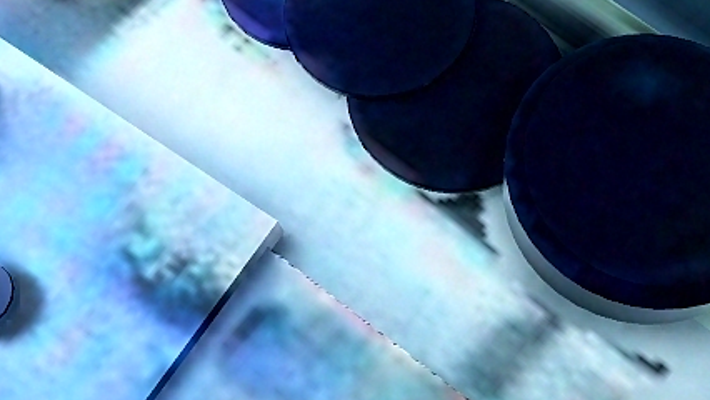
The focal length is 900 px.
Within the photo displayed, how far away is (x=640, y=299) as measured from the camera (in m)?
0.165

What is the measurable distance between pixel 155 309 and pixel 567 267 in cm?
8.1

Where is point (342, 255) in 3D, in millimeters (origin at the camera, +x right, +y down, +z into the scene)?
(-2, 12, 191)

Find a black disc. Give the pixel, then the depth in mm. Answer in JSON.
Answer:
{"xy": [417, 10], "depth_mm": 203}

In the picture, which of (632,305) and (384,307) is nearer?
(632,305)

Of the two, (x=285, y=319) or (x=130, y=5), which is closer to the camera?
(x=285, y=319)

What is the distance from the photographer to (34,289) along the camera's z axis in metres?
0.187

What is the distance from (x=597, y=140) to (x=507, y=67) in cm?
3.3

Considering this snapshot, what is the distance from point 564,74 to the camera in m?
0.179

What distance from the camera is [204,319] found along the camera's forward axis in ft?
0.598

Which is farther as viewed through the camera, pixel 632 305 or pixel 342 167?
pixel 342 167

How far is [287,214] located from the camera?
0.643ft

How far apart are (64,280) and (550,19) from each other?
119 millimetres

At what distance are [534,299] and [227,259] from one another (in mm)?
63

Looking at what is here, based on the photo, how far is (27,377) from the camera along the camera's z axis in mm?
182

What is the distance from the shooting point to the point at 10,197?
0.634 feet

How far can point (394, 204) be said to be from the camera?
194 mm

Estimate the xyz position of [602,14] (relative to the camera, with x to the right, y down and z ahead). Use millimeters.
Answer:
(57, -43, 203)
